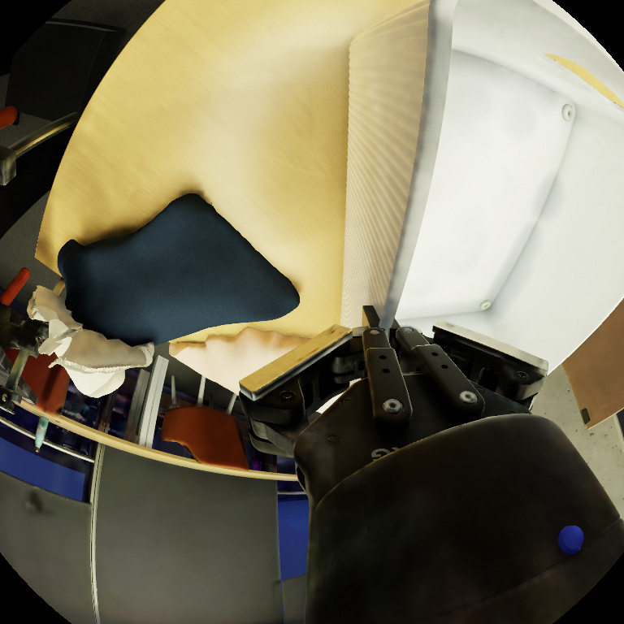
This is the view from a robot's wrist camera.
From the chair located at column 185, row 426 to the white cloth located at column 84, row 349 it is 177.8 cm.
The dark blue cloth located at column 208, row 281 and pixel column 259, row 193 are 10.2 cm apart.
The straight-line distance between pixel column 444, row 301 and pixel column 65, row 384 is 188.5 cm.
